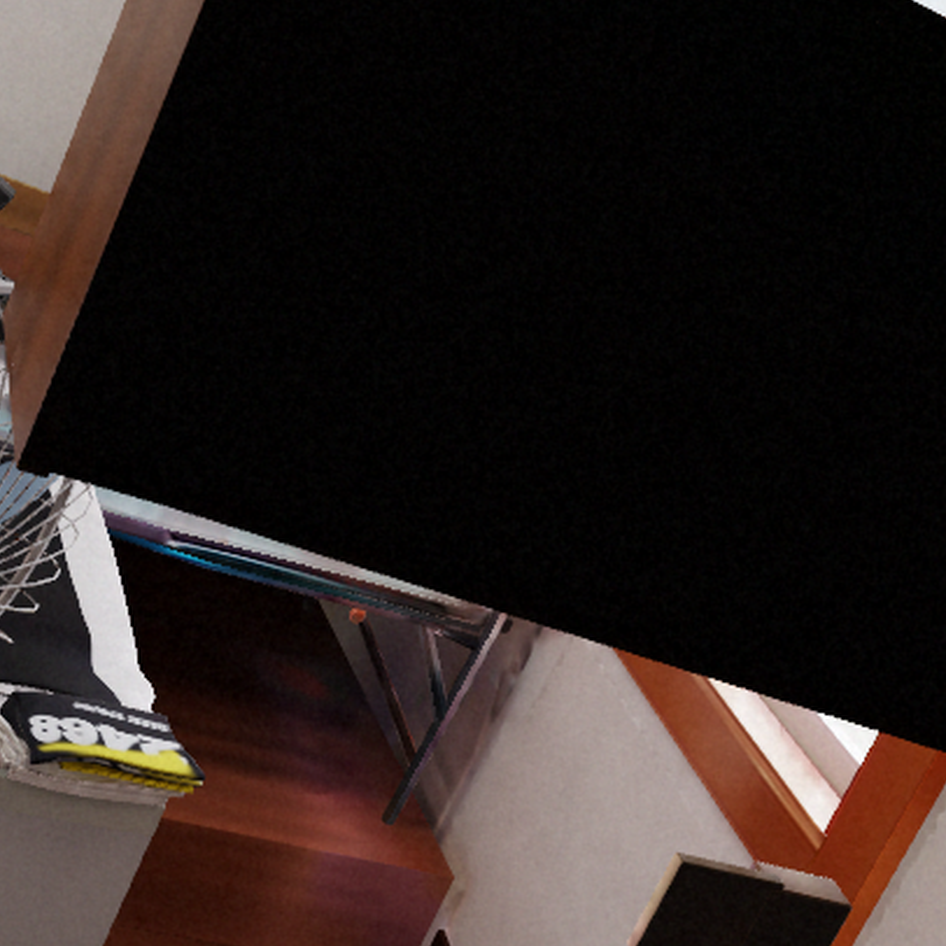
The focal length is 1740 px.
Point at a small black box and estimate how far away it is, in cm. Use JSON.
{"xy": [770, 928], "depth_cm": 121.8}
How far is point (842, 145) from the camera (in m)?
0.99
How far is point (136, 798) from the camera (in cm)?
167.7
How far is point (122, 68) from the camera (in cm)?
100.4
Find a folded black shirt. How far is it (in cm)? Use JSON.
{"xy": [138, 737], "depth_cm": 170.4}
